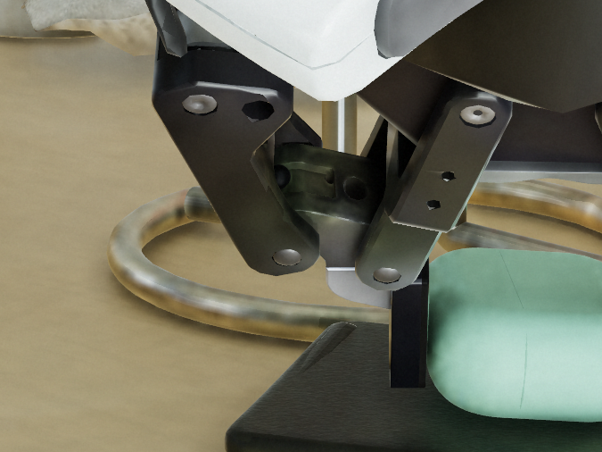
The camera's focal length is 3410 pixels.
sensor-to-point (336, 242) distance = 630 mm
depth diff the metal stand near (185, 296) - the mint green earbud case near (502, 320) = 125 mm
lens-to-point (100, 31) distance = 1002 mm
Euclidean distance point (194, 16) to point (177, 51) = 94 mm
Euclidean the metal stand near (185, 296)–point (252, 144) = 182 mm
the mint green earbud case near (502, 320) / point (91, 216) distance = 236 mm
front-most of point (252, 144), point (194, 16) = point (194, 16)
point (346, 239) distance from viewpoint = 629 mm
